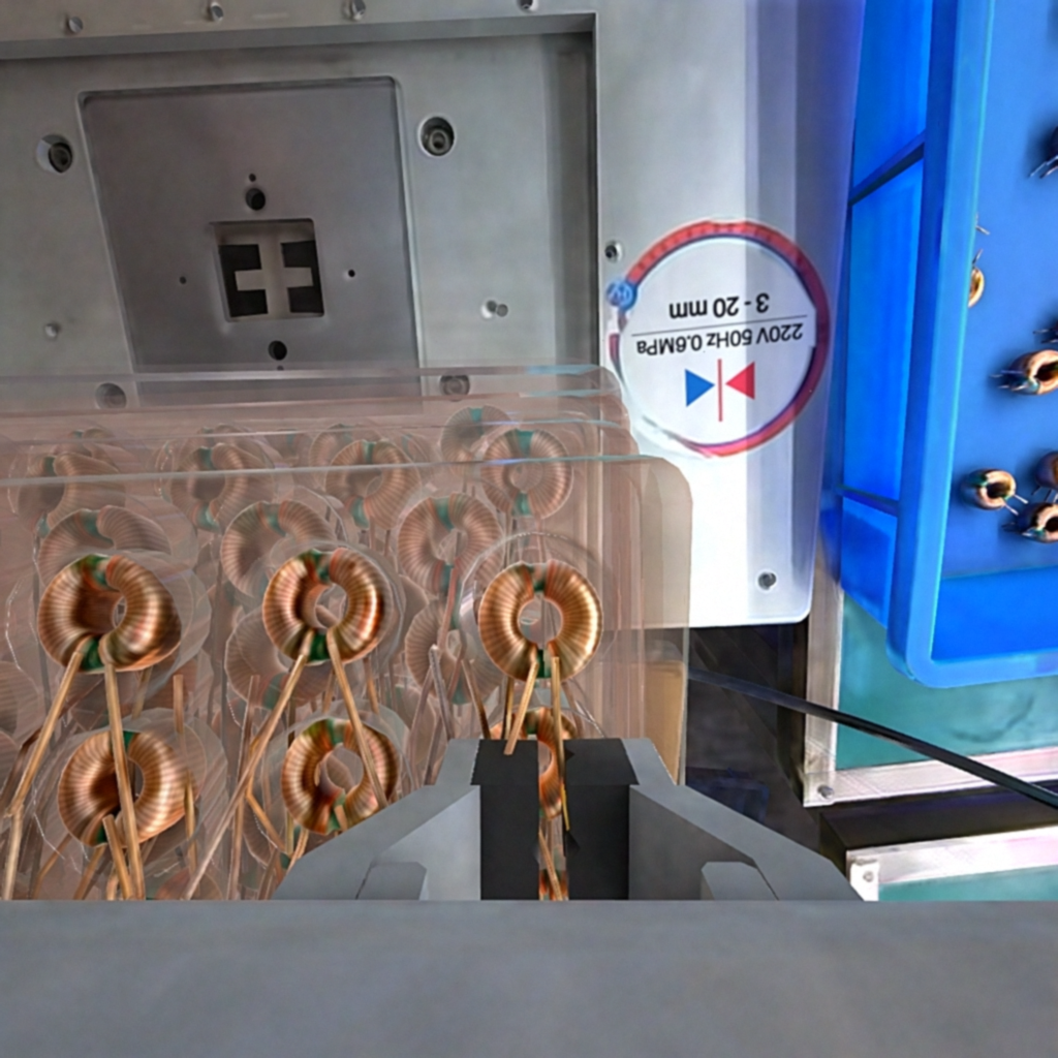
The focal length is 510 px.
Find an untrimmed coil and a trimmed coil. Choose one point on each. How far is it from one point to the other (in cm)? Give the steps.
Untrimmed coil: pixel (586, 612), depth ≈ 8.5 cm
Trimmed coil: pixel (999, 495), depth ≈ 27.2 cm
Difference across the image ≈ 24.2 cm
Depth difference = 27.2 − 8.5 = 18.7 cm
Distance = √(difference across the image² + depth difference²) = √(24.2² + 18.7²) = 30.6 cm
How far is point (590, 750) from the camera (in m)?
0.080
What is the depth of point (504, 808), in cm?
7.0
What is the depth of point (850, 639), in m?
0.310
